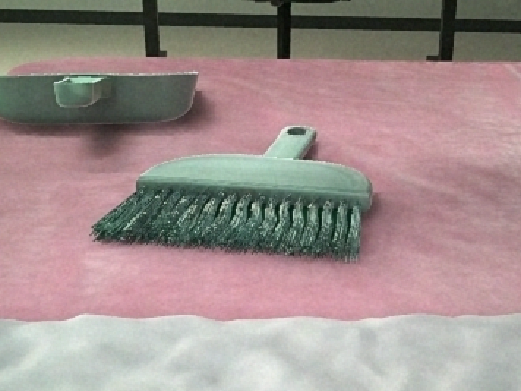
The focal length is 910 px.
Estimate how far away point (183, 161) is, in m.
0.486
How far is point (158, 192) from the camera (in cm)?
46.3
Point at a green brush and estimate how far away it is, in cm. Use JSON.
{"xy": [293, 208], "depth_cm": 45.2}
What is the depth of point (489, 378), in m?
0.299
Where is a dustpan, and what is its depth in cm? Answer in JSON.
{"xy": [60, 92], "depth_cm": 50.2}
